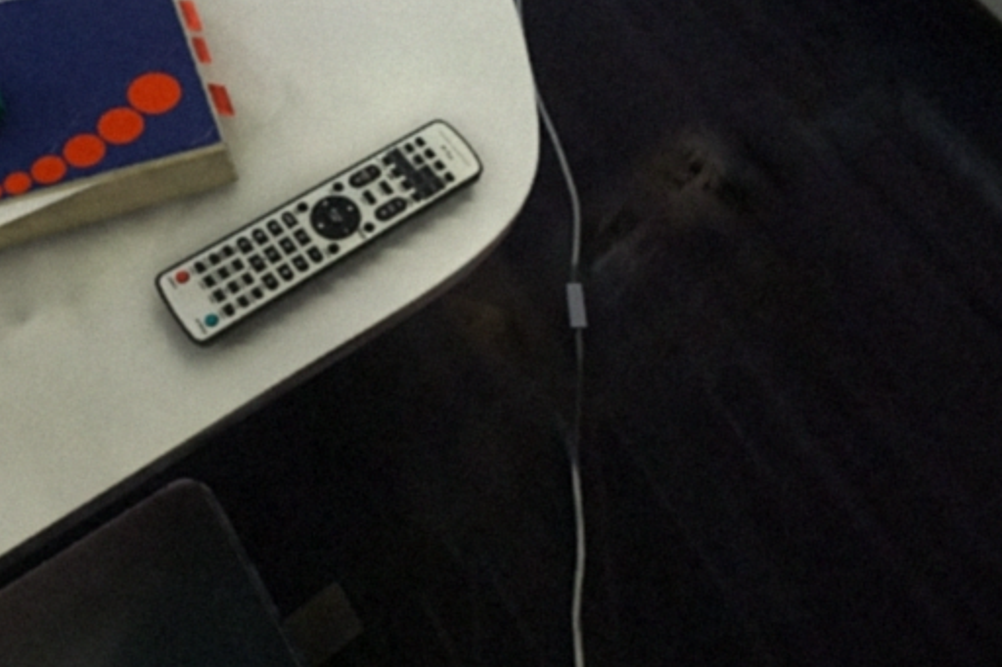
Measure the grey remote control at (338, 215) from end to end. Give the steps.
Actual size ≈ 20.4 cm
Edge pixels: (174, 317), (463, 138)
Apparent size = √((463 - 174)² + (317 - 138)²) = 340 px
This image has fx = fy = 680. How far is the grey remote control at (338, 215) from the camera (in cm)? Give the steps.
Distance = focal length · actual size / apparent size = 680 · 20.4 / 340 = 40.8 cm
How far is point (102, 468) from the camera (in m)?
0.349
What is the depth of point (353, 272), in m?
0.414
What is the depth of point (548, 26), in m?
1.531
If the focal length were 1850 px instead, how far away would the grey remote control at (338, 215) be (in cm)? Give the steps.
Distance = focal length · actual size / apparent size = 1850 · 20.4 / 340 = 111.0 cm
